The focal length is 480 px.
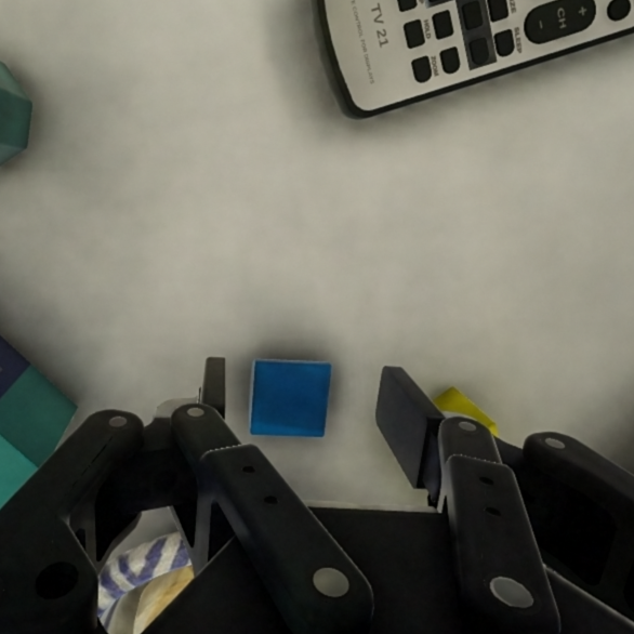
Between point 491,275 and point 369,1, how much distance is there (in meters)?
0.108

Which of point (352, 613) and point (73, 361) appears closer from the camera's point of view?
point (352, 613)

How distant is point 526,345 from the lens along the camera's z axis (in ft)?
0.691

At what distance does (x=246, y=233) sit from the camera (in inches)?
6.85

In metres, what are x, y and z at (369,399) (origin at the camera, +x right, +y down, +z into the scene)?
(0.018, 0.032, 0.204)

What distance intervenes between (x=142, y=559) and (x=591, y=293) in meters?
0.193

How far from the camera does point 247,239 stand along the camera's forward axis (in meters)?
0.175

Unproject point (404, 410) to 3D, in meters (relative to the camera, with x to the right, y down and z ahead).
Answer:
(0.024, 0.027, 0.154)

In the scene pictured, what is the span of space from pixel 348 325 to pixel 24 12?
15.9cm

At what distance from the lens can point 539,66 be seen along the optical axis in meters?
0.179

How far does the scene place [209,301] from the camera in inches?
7.02

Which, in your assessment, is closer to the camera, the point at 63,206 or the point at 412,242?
the point at 63,206

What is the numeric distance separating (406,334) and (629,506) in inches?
3.80

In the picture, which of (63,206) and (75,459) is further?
(63,206)

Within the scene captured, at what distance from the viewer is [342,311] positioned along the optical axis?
191 mm

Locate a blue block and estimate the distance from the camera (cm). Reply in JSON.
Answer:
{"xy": [280, 397], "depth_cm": 18.0}

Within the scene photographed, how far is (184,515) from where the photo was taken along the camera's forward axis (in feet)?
0.373

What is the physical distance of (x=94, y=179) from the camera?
157 millimetres
